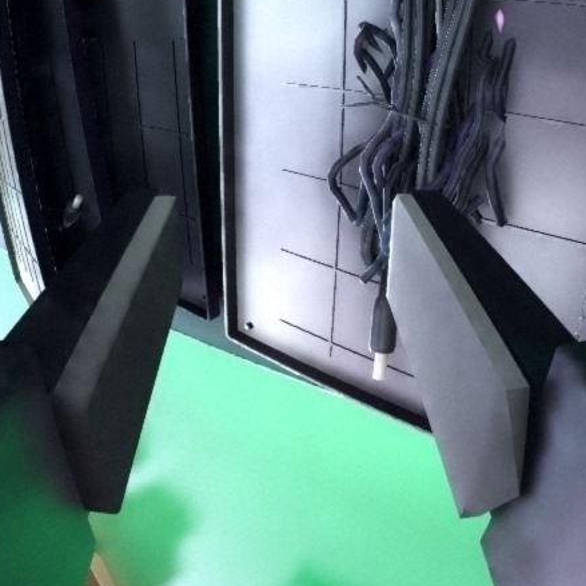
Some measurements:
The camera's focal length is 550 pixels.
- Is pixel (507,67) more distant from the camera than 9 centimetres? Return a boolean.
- True
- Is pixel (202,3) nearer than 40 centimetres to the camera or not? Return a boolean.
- True
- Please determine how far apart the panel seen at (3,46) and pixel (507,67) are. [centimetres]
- 23.7 centimetres or so.
